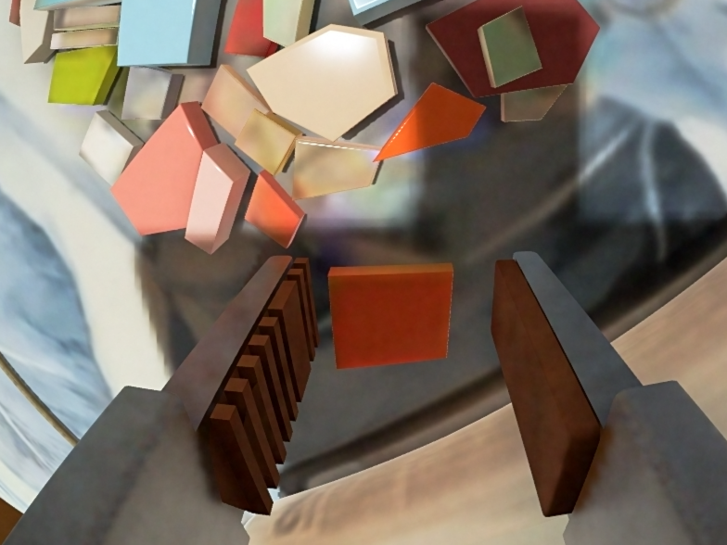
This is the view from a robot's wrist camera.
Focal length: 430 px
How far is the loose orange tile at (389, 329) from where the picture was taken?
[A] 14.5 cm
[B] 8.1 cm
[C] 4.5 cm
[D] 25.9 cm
B
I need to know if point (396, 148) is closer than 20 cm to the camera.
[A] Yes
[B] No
A
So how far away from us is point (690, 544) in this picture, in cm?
1.7 cm
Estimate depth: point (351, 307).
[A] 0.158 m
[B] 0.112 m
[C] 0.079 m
C
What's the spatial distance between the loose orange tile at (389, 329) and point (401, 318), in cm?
0.3 cm
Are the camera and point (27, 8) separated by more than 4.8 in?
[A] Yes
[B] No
B
